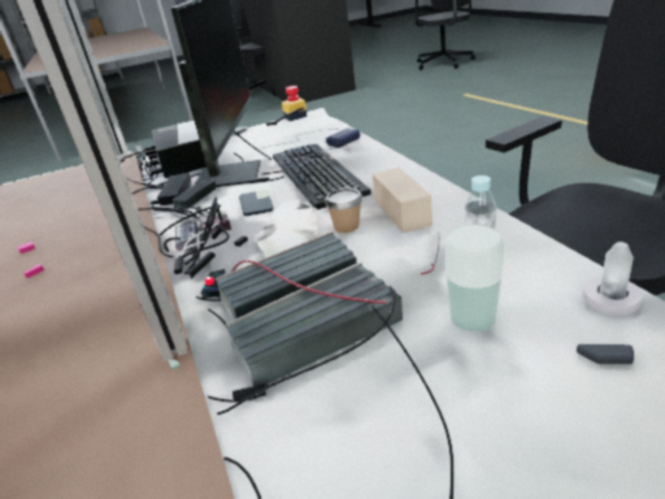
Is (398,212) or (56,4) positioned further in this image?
(398,212)

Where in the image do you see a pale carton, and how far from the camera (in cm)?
(409, 194), 104.5 cm

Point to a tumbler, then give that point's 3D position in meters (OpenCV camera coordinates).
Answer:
[478, 267], at (0.204, 0.024, 0.704)

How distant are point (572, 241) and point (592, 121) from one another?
45.0cm

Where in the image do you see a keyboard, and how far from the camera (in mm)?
(298, 166), 1417 mm

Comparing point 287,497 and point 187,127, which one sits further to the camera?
point 187,127

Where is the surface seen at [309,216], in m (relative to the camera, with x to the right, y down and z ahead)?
(-0.052, -0.076, 1.160)

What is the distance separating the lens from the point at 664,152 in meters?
1.412

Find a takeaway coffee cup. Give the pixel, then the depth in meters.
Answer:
[350,198], 1.074 meters

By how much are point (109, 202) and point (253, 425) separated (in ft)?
1.165

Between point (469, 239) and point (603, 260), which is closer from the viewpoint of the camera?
point (469, 239)

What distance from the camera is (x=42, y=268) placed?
1.108 metres

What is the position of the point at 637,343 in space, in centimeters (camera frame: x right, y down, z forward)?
(42.7, 13.2, 70.7)

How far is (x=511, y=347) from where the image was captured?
2.407ft

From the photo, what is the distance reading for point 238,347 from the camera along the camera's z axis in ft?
2.417

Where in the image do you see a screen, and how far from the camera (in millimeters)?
(221,52), 1326 millimeters

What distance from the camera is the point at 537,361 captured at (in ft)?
2.308

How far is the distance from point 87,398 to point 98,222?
661mm

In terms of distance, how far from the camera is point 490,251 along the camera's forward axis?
69.8cm

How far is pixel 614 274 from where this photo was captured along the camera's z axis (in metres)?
0.752

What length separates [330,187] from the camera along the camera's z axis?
4.110 ft

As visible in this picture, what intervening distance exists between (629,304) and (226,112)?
1011 millimetres
